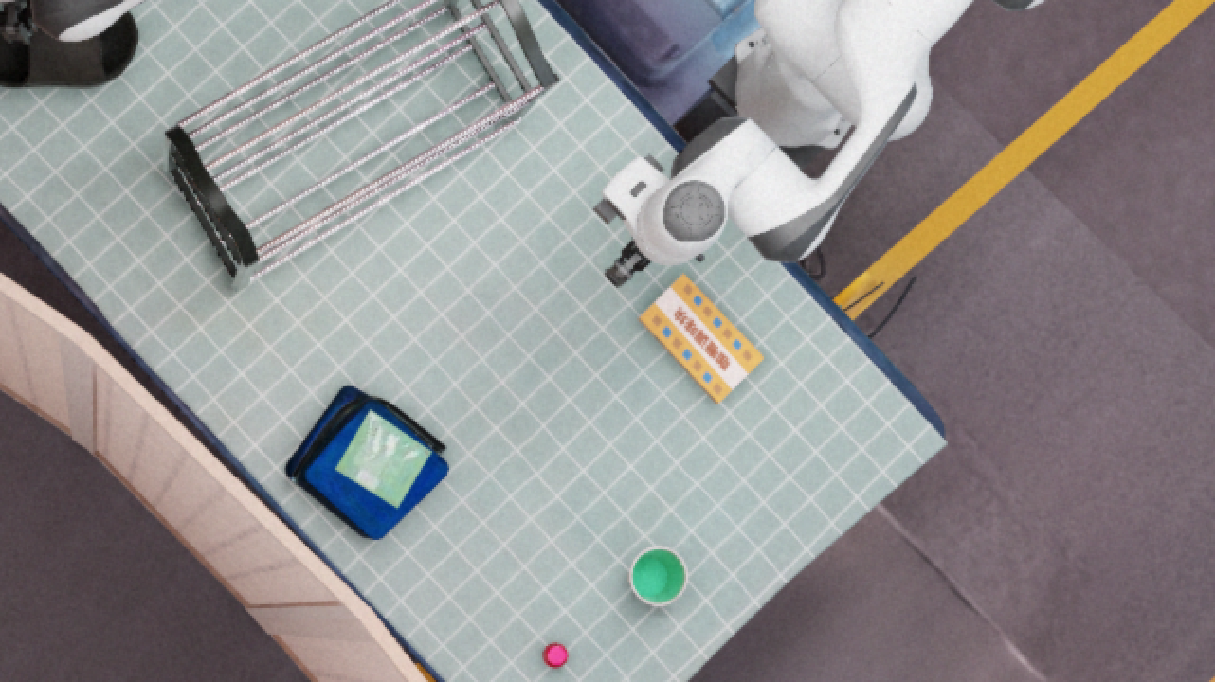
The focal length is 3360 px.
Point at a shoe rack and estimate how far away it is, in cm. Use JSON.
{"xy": [179, 154], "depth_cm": 409.5}
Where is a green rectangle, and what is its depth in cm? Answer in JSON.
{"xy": [380, 453], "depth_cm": 423.0}
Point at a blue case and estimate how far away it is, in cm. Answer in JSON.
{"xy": [319, 465], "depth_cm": 421.6}
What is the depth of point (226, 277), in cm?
427.1
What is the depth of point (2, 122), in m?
4.25
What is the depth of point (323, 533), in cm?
424.8
